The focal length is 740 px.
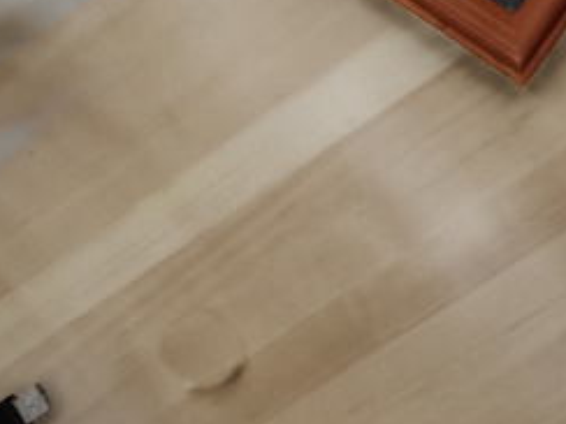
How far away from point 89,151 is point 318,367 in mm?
136

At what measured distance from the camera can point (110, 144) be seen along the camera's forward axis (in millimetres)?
331

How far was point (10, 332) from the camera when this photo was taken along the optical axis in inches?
13.60

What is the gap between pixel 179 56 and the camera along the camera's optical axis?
1.051 ft

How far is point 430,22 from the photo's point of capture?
0.27 metres

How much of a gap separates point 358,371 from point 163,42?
161 millimetres

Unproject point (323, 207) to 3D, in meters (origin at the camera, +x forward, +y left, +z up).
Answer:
(0.301, -0.017, 0.002)

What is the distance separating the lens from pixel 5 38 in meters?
0.35

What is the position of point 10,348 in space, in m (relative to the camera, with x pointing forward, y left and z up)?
(0.345, 0.116, -0.058)

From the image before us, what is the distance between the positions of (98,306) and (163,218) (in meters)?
0.05

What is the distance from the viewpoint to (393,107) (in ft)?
0.96

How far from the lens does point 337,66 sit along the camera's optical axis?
29.9 centimetres

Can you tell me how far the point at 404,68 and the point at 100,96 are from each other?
0.439 feet

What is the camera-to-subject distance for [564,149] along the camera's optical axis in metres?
0.27

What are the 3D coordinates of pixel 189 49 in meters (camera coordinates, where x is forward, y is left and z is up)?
(0.319, 0.040, 0.070)

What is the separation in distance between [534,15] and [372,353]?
0.14m

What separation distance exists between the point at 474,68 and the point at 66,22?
0.18 m

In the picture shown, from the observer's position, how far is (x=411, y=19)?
28.9cm
